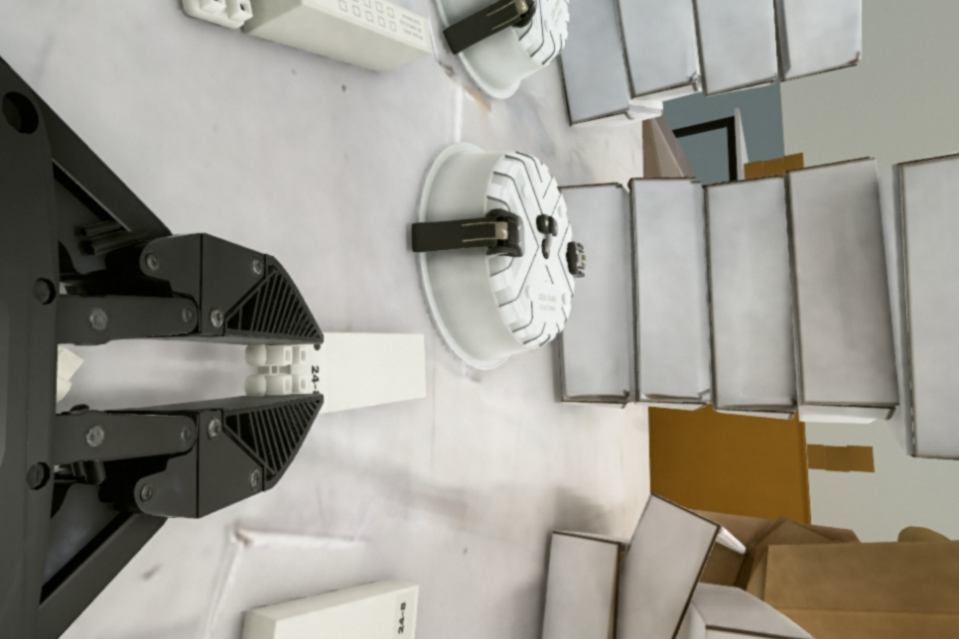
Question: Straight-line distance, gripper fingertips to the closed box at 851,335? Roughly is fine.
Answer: 43 cm away.

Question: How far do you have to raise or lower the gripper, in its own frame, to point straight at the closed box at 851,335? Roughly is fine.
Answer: Shift 2 cm up.

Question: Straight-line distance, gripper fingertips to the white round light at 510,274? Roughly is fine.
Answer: 16 cm away.

